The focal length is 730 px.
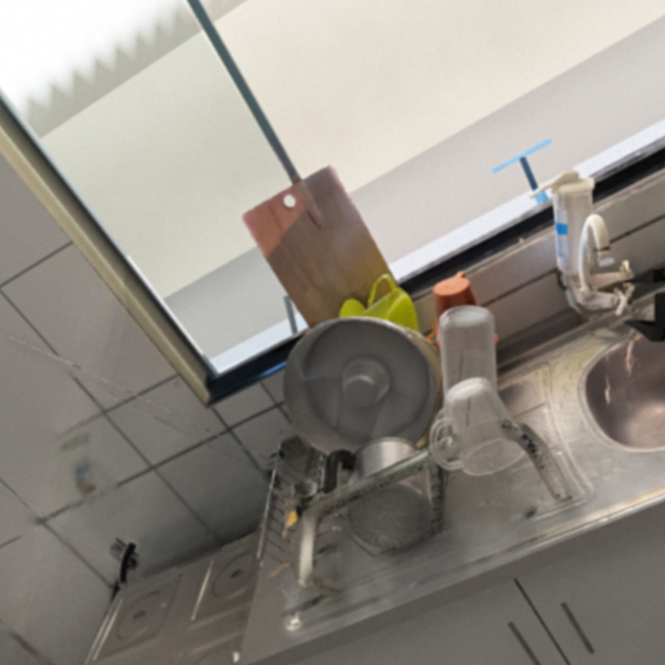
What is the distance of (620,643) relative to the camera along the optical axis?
38.16 inches

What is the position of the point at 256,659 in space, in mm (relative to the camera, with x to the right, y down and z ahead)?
(-107, 459, 994)

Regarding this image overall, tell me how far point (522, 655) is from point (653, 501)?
1.089 feet

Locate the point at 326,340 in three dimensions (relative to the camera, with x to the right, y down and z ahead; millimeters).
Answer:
(-7, 17, 1183)

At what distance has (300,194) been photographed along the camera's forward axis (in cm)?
128.3

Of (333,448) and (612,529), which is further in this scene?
(333,448)

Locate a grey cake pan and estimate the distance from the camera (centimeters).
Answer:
[370, 359], 116.6 centimeters

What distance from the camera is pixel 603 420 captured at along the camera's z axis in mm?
1129

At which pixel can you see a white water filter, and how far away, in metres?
(568, 224), 1.144 metres

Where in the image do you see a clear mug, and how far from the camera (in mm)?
(494, 452), 882 mm

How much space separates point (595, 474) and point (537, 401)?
23.8 cm

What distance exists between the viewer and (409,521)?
38.92 inches

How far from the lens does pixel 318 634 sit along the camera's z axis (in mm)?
965

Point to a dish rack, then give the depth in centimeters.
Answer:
[424,461], 91.8 centimeters

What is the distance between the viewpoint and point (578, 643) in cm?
97.5

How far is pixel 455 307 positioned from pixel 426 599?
42.4cm

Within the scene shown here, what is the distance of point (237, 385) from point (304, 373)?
0.295 m

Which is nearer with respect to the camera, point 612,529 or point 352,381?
point 612,529

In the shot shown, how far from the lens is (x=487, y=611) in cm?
96.2

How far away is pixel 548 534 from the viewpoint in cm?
88.4

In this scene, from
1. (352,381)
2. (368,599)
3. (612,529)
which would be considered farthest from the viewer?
(352,381)
